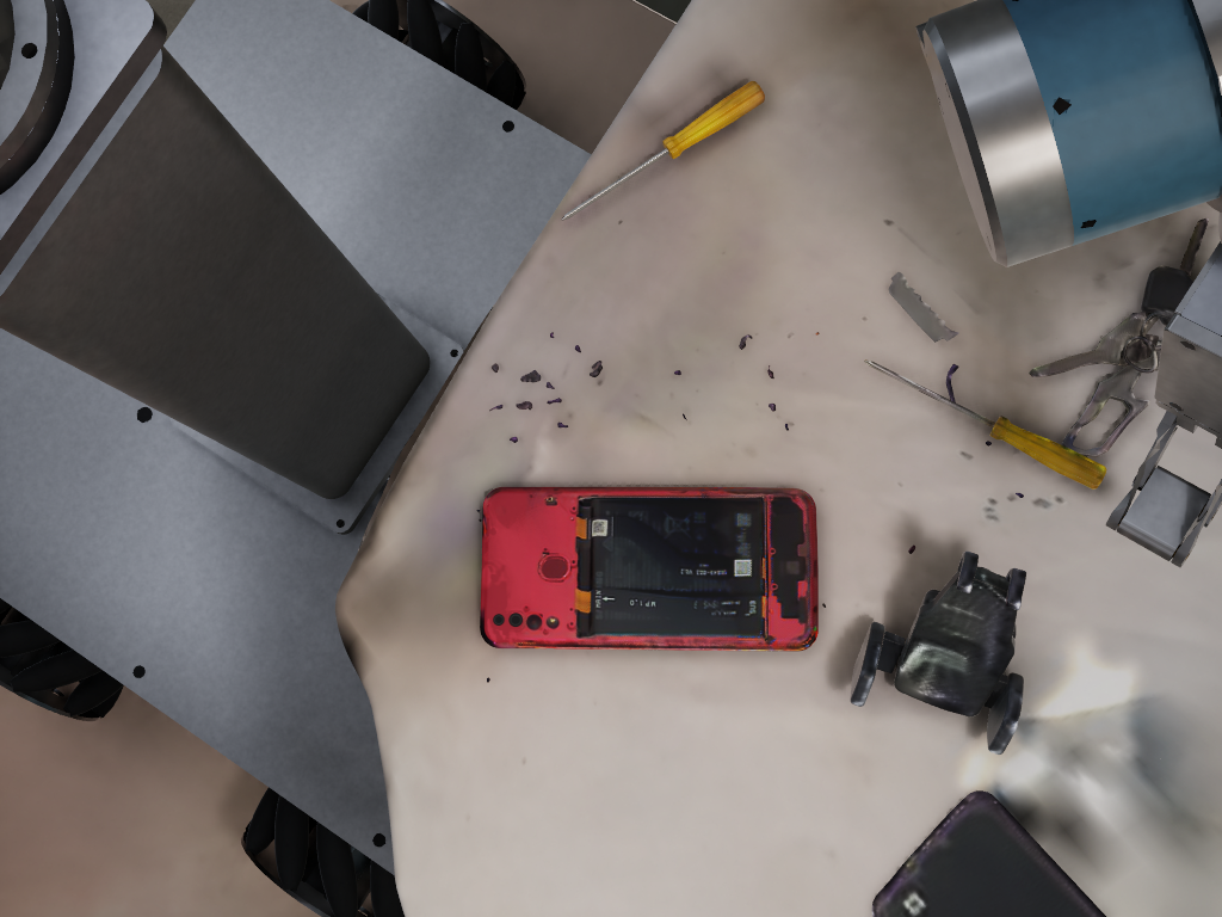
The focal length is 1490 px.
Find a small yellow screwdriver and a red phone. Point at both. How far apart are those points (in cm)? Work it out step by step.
Small yellow screwdriver: pixel (730, 105), depth ≈ 76.8 cm
Red phone: pixel (664, 573), depth ≈ 73.4 cm
Gap across the image ≈ 24.2 cm
Depth gap = 76.8 - 73.4 = 3.4 cm
Total distance = sqrt(gap across the image^2 + depth gap^2) = sqrt(24.2^2 + 3.4^2) = 24.4 cm
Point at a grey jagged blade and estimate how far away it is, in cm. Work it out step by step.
Location: (900, 287)
Opposite edges: (892, 281), (949, 340)
Size in pixels = sqrt((949 - 892)^2 + (340 - 281)^2) = 82 px
Real size ≈ 4.1 cm
Depth = focal length * real size / size in pixels = 1490 * 4.1 / 82 = 74.5 cm
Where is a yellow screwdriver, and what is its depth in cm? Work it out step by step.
Location: (1091, 477)
Opposite edges: (864, 360), (1102, 480)
Size in pixels = sqrt((1102 - 864)^2 + (480 - 360)^2) = 267 px
Real size ≈ 12.9 cm
Depth = focal length * real size / size in pixels = 1490 * 12.9 / 267 = 72.0 cm
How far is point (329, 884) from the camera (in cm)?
124.3
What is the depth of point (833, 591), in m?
0.735
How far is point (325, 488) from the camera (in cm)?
111.1
